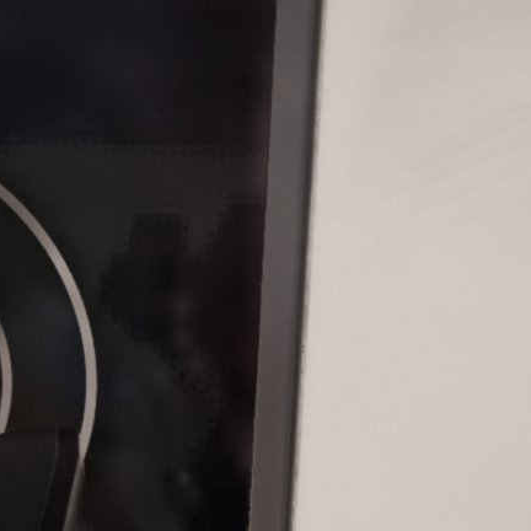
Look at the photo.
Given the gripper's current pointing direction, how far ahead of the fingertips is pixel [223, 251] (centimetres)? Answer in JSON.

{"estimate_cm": 7}

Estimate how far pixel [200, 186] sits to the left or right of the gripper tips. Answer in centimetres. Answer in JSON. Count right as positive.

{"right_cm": -2}

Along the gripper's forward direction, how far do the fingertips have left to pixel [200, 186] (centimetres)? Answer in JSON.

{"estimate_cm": 8}

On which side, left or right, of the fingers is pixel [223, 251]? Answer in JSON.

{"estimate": "left"}

